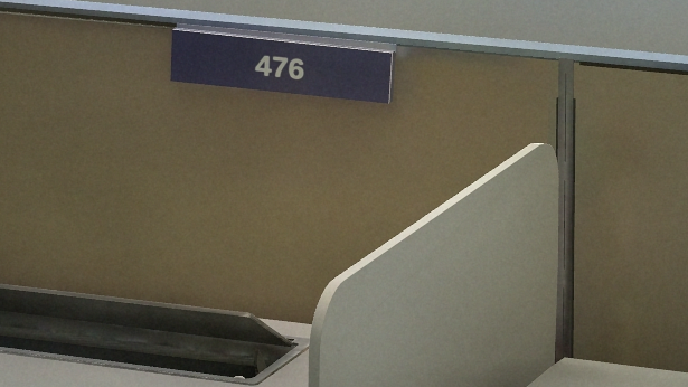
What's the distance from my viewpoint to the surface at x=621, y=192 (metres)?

3.14 m

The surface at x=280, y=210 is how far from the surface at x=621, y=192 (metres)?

0.34 m

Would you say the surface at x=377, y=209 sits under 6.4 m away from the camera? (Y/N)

Y

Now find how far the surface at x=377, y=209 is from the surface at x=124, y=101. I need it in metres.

0.27 m

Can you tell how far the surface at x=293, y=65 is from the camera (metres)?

3.22 m

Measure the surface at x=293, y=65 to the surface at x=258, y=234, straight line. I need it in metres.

0.17 m

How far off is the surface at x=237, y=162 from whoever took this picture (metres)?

3.28 m

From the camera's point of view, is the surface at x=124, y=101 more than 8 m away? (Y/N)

N

